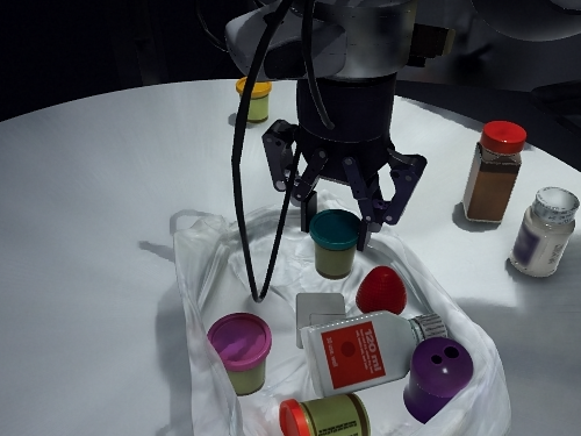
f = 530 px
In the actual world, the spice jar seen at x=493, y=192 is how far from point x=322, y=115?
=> about 30.8 cm
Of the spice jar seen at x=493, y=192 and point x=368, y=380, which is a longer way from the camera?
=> the spice jar seen at x=493, y=192
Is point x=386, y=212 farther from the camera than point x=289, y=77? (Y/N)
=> Y
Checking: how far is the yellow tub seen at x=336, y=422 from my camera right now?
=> about 37.1 cm
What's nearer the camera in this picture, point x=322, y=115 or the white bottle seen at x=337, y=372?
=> point x=322, y=115
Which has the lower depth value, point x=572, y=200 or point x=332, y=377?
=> point x=332, y=377
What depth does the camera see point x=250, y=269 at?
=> about 38.1 cm
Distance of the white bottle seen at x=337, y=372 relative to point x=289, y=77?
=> about 22.2 cm
